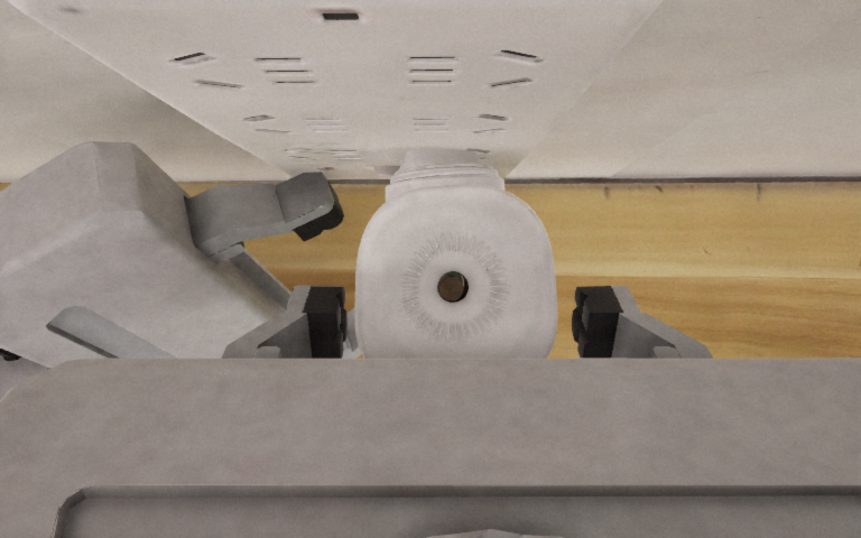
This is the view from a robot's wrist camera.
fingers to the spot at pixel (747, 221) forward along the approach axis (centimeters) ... 21.8
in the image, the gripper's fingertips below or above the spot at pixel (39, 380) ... above
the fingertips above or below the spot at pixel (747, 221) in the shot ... below
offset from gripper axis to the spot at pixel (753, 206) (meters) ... 0.206 to the right, 0.068 down
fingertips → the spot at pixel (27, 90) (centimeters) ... 17.6
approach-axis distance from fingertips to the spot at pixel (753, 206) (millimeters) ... 222
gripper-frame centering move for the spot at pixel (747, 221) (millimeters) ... 201 to the right, 76 down
